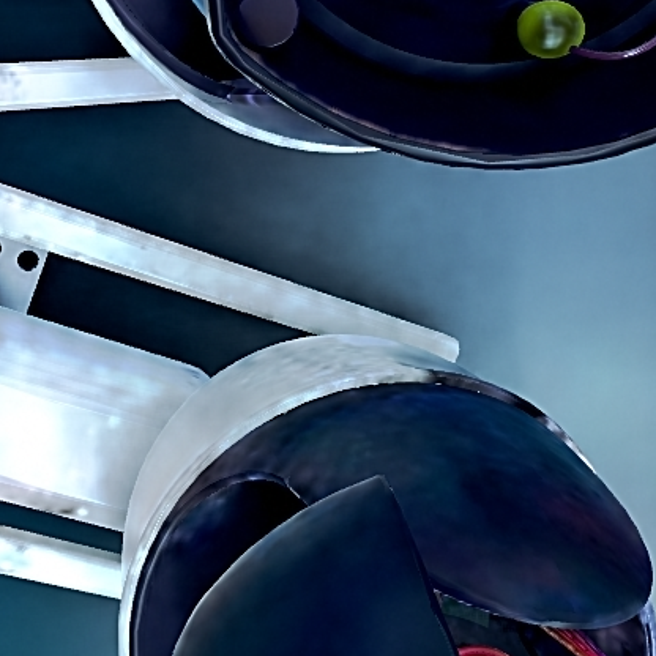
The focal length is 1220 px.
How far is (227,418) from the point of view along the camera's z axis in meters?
0.27

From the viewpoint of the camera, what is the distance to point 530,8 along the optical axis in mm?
165

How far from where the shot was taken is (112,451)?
30.8 centimetres

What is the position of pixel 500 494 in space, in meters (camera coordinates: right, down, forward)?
(0.032, 0.031, 0.228)

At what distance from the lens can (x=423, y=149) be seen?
157mm

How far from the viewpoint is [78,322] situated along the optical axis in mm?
360

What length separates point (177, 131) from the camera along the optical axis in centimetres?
34.9

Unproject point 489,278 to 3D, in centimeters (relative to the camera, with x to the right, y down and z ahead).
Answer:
(4.8, -1.5, 36.7)

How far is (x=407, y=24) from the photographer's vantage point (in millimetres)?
189

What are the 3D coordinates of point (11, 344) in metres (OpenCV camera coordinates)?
(-0.079, 0.004, 0.298)

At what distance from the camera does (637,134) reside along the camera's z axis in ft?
0.52

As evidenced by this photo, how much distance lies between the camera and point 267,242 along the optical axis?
35.9 centimetres
